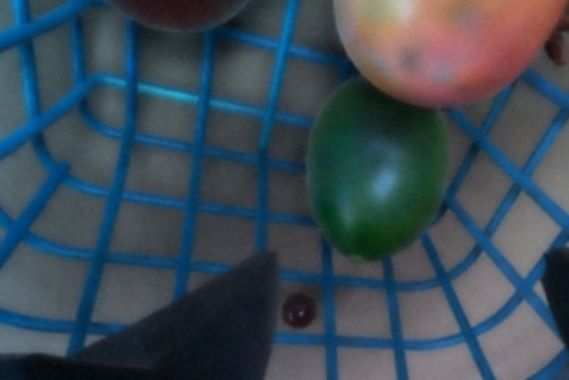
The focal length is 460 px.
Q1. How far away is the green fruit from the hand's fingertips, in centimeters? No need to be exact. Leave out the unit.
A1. 6

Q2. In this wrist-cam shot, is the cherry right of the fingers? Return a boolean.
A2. False

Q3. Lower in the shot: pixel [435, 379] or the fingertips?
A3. Pixel [435, 379]

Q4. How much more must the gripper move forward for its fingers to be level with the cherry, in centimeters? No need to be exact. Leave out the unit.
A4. 13

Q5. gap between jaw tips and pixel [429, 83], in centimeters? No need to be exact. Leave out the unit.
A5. 6

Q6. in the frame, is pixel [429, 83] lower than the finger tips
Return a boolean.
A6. False

